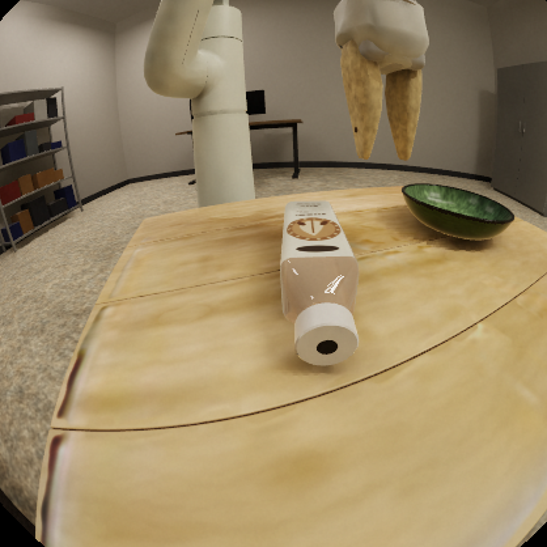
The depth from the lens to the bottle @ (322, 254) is 17.6 cm.
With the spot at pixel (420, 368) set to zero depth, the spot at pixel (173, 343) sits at 4.0 cm.
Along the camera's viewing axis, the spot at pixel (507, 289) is 19.8 cm out.
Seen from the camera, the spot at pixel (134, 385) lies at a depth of 15.0 cm.
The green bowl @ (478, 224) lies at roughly 25.2 cm from the camera.
